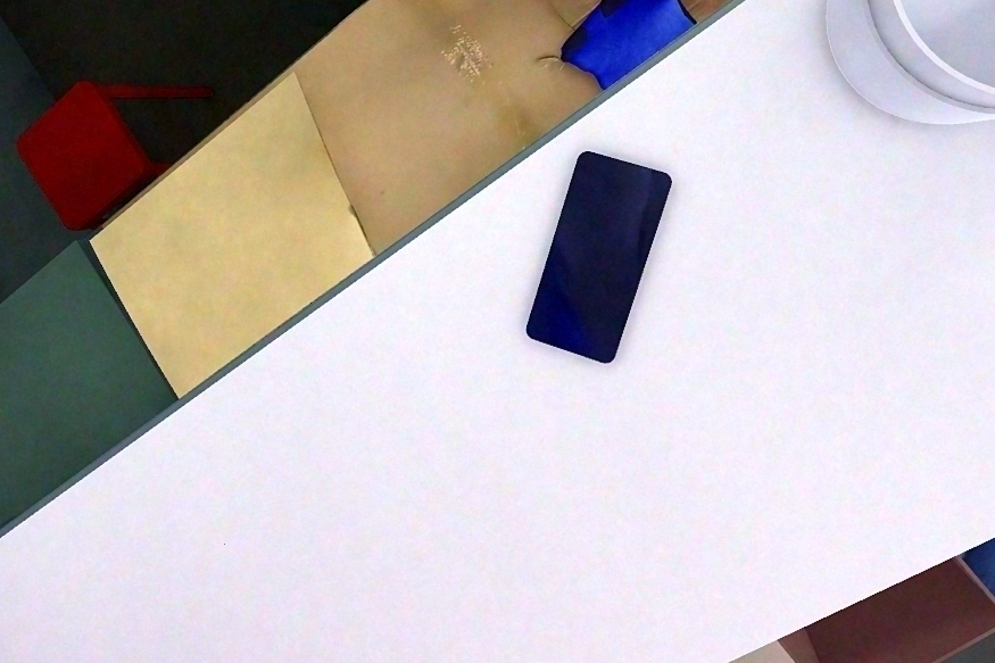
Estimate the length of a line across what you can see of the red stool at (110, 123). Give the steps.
True size ~ 26.9 cm
Endpoints: (76, 83), (154, 176)
Size in the image = sqrt((154 - 76)**2 + (176 - 83)**2) = 121 px
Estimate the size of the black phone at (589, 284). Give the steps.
True size ~ 15.2 cm
Endpoints: (569, 351), (627, 161)
Size in the image = sqrt((627 - 569)**2 + (351 - 161)**2) = 199 px
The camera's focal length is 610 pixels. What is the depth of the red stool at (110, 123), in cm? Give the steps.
Distance from the camera = focal length * true size / size in the image = 610 * 26.9 / 121 = 135.6 cm
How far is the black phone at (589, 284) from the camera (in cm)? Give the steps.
Distance from the camera = focal length * true size / size in the image = 610 * 15.2 / 199 = 46.6 cm
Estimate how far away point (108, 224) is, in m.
1.087
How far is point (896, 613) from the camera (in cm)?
71.4
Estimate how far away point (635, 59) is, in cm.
84.8
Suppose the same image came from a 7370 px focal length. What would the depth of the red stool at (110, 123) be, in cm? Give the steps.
Distance from the camera = focal length * true size / size in the image = 7370 * 26.9 / 121 = 1638.5 cm
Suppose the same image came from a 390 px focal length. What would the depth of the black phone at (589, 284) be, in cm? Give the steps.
Distance from the camera = focal length * true size / size in the image = 390 * 15.2 / 199 = 29.8 cm
